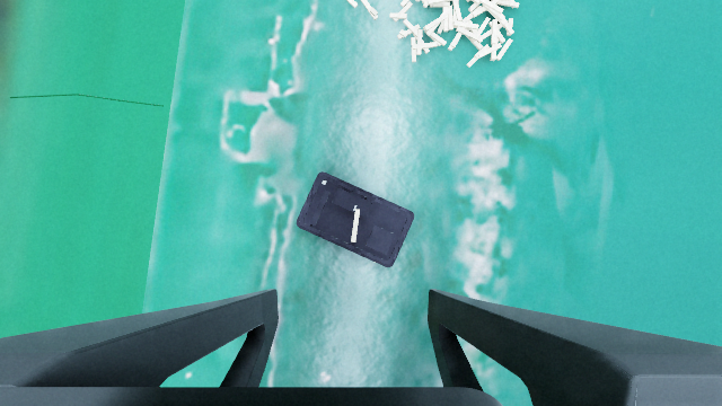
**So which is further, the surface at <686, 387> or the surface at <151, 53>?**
The surface at <151, 53>

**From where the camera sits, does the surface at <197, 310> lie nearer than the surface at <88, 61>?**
Yes

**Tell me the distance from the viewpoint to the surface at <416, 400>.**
2.7 cm

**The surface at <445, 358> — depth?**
8.7 cm

